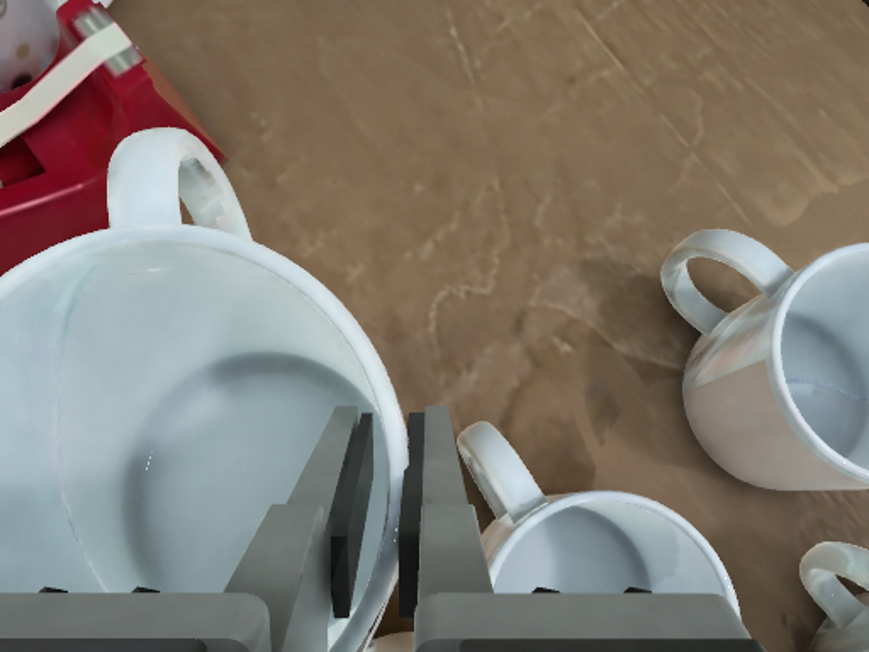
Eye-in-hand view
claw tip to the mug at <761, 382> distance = 17 centimeters
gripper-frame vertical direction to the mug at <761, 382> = down
